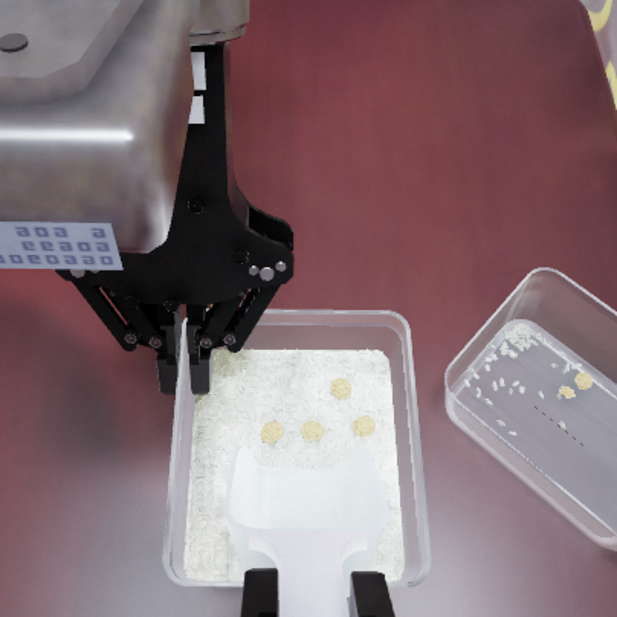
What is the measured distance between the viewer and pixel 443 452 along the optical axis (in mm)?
394

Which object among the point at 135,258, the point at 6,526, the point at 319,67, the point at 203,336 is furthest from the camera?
the point at 319,67

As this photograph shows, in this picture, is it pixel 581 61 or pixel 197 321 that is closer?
pixel 197 321

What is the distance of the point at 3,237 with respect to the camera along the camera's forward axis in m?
0.10

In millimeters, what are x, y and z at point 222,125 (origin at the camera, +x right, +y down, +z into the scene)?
(-29, -61, 215)

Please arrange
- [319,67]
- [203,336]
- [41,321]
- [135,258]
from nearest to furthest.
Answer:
[135,258] < [203,336] < [41,321] < [319,67]

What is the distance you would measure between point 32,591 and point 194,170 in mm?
261

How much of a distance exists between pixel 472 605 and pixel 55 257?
33.4 cm

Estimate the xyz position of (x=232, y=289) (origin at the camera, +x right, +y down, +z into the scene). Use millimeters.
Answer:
(-29, -7, 248)

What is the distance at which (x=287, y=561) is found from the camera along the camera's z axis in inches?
7.30

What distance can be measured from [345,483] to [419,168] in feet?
0.93

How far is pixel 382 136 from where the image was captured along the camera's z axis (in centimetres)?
48.9

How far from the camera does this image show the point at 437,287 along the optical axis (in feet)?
1.44

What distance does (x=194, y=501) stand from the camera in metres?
0.29

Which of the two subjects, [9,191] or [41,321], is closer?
[9,191]

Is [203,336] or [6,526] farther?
[6,526]

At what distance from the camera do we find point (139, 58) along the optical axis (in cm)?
9.5

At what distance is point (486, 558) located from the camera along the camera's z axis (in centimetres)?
37.1

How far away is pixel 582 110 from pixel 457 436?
28.2 centimetres

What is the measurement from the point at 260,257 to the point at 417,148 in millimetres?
282

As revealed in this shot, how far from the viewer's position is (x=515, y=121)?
500 mm

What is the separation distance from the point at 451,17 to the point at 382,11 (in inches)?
2.28

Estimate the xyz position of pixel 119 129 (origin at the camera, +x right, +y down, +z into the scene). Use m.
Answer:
(-0.025, -0.024, 0.085)
